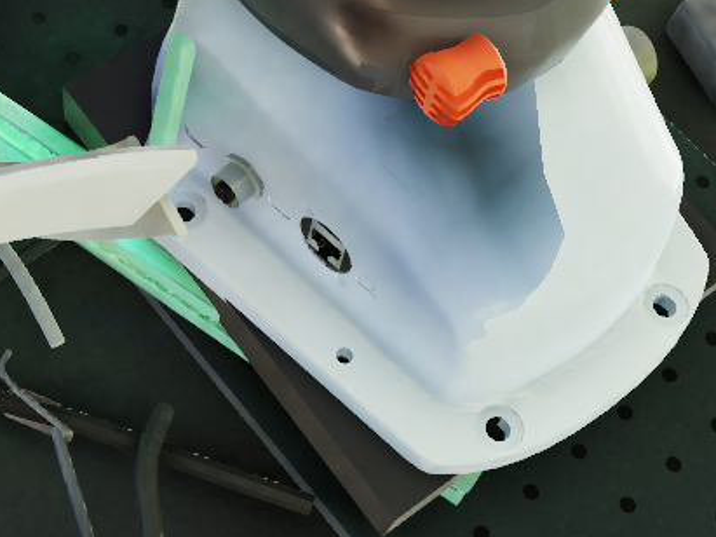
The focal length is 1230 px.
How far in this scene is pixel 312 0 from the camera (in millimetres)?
334

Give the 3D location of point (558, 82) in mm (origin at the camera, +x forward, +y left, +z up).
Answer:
(373, -59, 55)

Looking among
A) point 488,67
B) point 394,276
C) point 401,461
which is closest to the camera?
point 488,67

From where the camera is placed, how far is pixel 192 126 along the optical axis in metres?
0.419

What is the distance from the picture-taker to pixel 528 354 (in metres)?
0.403

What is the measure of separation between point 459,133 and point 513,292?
0.170 feet

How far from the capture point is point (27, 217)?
285 millimetres

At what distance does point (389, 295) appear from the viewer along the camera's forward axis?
0.398 meters

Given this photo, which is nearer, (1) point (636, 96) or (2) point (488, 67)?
(2) point (488, 67)

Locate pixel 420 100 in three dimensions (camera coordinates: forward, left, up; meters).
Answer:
(0.340, -0.017, 0.046)

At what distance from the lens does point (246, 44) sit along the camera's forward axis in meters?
0.371

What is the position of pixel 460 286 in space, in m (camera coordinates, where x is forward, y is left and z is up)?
(0.376, -0.031, -0.005)

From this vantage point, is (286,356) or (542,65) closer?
(542,65)

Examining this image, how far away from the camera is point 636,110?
1.302 ft

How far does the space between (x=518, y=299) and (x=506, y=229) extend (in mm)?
22

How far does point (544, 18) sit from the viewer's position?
33.7 centimetres

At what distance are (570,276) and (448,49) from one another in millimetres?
92

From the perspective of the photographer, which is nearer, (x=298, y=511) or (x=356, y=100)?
(x=356, y=100)

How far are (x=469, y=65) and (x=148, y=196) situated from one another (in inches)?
3.57

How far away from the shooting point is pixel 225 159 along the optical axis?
413 mm

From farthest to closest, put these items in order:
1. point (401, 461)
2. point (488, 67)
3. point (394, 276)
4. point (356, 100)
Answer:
point (401, 461) > point (394, 276) > point (356, 100) > point (488, 67)

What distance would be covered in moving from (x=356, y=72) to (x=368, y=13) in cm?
2.3

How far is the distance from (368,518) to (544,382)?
0.077m
